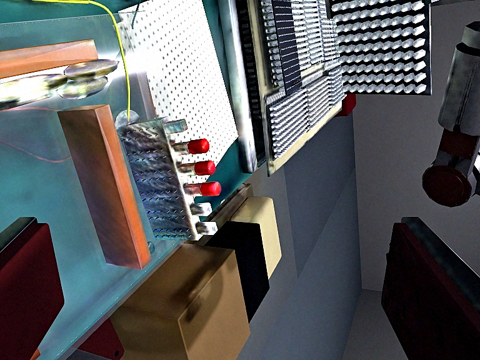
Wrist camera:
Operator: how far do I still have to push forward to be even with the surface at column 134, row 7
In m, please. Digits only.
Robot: 0.261
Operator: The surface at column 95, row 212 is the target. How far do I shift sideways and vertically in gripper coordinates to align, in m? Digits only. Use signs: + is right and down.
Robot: -0.085, 0.061
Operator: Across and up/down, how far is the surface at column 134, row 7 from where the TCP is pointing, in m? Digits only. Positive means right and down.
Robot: -0.078, -0.059
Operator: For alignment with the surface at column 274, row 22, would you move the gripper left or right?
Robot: right
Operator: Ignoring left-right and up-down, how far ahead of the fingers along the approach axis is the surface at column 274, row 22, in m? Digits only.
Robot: 0.379
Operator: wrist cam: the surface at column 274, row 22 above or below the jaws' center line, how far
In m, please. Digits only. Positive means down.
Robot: -0.047
